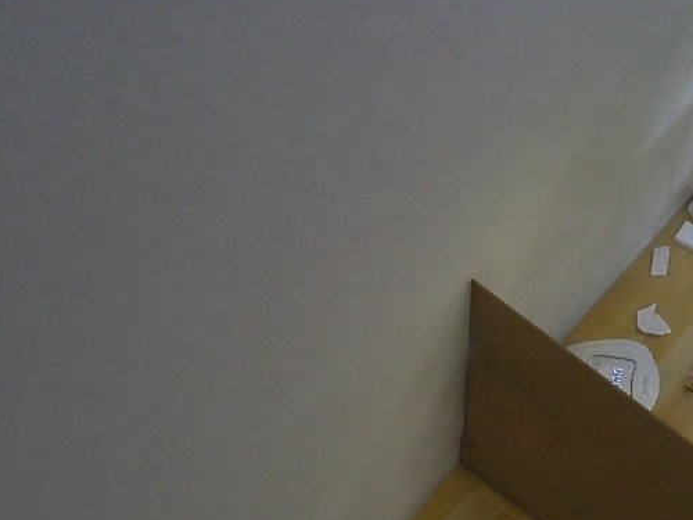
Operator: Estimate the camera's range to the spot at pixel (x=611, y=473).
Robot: 2.22 m
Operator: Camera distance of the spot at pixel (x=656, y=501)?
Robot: 2.17 m
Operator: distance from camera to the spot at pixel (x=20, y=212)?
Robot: 1.27 m
